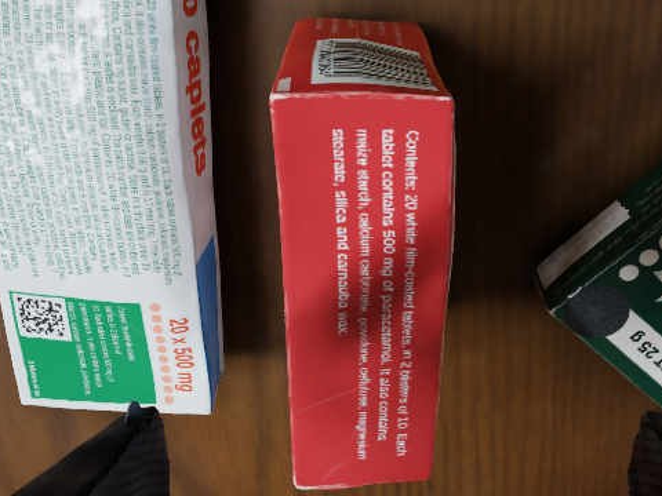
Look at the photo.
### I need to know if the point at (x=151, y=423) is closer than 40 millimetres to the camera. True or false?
False

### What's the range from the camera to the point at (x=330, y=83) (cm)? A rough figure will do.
~11 centimetres

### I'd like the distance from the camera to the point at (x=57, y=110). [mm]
~153 millimetres

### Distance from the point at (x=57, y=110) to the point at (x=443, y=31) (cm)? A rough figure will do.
~9 centimetres

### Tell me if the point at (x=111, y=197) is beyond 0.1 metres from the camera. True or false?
True

